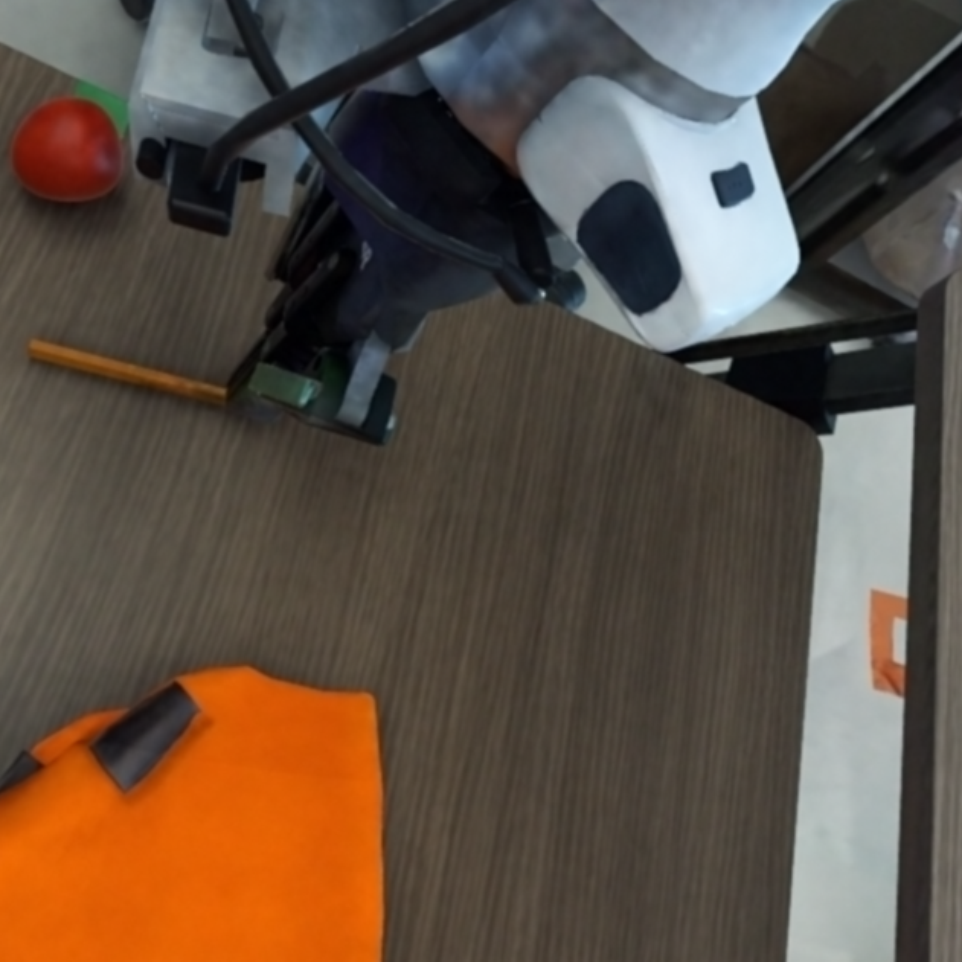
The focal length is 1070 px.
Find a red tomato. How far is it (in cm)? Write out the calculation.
Position in the image: (58, 159)
Edge pixels: (10, 149), (121, 149)
Size in pixels = 121 - 10 = 111 px
Actual size ~ 4.2 cm
Depth = focal length * actual size / size in pixels = 1070 * 4.2 / 111 = 40.5 cm
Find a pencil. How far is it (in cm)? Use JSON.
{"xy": [110, 365], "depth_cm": 41.8}
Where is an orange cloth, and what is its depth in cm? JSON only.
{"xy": [142, 918], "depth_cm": 32.3}
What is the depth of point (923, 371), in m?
0.43
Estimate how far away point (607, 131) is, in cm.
25.6
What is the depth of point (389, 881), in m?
0.40
